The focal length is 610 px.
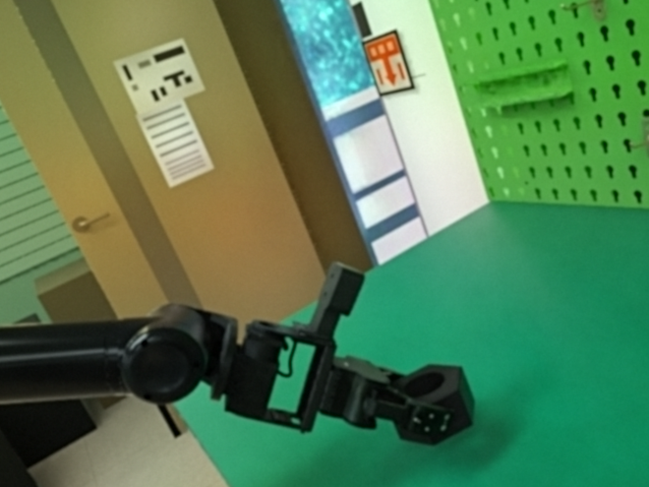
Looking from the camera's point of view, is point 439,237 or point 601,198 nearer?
point 601,198

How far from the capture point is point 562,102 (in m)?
1.160

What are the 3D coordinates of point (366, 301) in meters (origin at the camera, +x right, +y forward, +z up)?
(0.083, 1.191, -0.116)

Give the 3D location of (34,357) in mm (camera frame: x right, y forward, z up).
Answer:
(-265, 565, -105)

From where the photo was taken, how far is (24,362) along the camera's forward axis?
1.847 ft

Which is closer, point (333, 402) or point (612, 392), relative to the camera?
point (333, 402)

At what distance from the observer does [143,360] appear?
0.561 meters

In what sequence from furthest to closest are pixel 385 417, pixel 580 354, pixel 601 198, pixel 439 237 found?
pixel 439 237
pixel 601 198
pixel 580 354
pixel 385 417

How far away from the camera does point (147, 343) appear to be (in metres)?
0.563

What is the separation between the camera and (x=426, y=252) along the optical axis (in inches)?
51.95

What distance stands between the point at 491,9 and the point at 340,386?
90.3 centimetres

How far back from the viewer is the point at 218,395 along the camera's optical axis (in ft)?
1.966

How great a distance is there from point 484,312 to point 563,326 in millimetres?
150

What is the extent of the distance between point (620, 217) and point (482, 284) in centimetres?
30.0

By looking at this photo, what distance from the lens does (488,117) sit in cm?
135.7

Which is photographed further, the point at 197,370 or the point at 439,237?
the point at 439,237

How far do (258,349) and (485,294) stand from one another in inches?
21.25

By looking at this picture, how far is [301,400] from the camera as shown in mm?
661

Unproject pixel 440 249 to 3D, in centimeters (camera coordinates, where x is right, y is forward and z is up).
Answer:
(25.2, 130.5, -1.4)

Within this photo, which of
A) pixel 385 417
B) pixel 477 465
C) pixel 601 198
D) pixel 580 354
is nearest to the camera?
pixel 385 417

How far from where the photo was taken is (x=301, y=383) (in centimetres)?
97.9

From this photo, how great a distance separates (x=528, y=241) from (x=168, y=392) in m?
0.822

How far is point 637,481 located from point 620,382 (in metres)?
0.160
